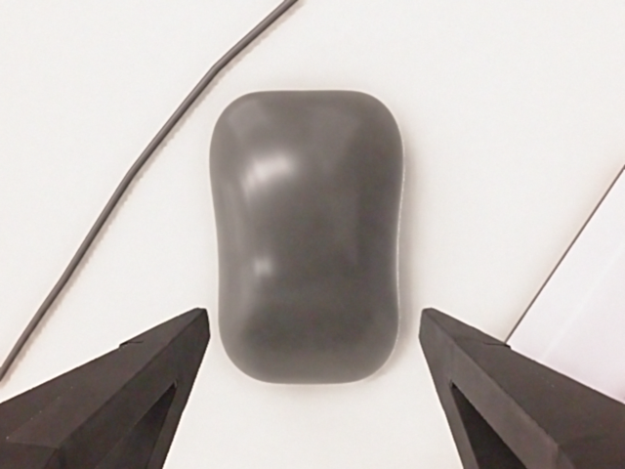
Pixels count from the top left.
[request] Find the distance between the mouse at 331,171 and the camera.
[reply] 16.2 cm
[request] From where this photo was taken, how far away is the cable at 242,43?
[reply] 18.5 cm
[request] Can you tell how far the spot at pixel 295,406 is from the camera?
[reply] 21.8 cm
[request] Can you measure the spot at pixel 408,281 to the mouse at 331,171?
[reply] 6.4 cm
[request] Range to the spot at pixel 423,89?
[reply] 19.1 cm
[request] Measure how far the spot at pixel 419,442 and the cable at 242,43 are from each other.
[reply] 16.4 cm
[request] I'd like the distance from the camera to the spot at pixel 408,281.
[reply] 20.6 cm
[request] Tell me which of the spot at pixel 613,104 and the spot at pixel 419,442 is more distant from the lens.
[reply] The spot at pixel 419,442
